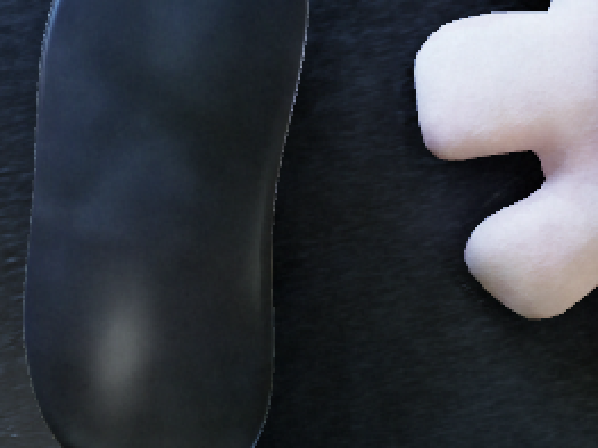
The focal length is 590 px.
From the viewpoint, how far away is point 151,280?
0.153m

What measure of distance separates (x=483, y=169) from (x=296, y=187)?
6.4 cm

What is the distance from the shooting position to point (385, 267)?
0.700 ft

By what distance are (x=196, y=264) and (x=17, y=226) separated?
0.076 meters

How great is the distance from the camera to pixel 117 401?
6.04 inches

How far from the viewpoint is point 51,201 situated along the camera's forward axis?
148 millimetres

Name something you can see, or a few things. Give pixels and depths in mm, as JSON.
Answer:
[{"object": "black glasses case", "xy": [123, 189], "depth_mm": 150}]

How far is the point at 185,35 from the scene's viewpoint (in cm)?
15.4

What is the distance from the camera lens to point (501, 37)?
7.43 inches

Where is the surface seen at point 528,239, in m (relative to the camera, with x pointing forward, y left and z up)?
(0.196, -0.065, -0.006)

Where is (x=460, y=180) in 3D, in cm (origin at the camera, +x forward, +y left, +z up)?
(21.8, -5.1, 1.4)

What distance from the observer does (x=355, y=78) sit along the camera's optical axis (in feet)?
0.689

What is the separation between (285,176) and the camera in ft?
0.675
